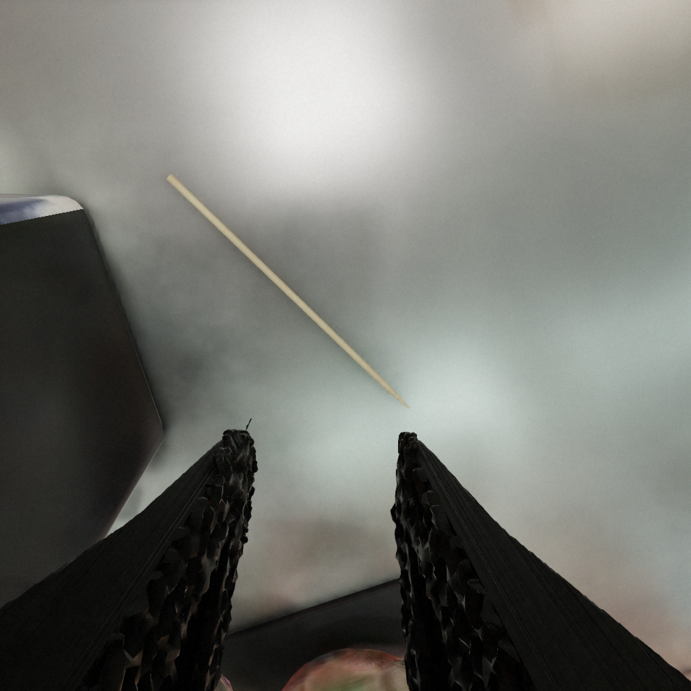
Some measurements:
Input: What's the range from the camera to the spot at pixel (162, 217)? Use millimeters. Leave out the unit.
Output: 189
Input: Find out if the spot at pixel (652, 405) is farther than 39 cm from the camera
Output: No.
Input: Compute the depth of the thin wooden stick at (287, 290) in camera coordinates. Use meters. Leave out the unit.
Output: 0.201
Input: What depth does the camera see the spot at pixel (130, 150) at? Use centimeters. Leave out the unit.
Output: 17.9
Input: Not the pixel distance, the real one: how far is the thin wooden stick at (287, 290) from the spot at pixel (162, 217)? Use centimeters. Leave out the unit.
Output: 5.9
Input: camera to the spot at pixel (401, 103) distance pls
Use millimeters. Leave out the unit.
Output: 180
